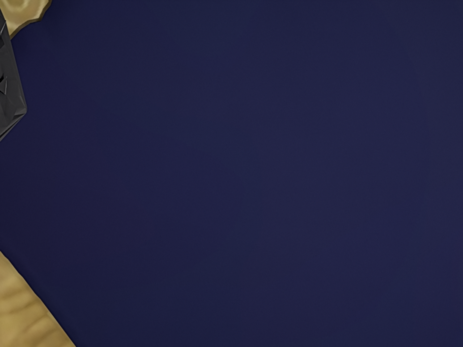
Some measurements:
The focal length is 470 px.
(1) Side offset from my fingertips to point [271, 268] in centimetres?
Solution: right: 1.6cm
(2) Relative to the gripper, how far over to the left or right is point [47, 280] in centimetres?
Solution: left: 14.3cm
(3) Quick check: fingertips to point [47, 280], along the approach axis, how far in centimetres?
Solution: 14.6cm
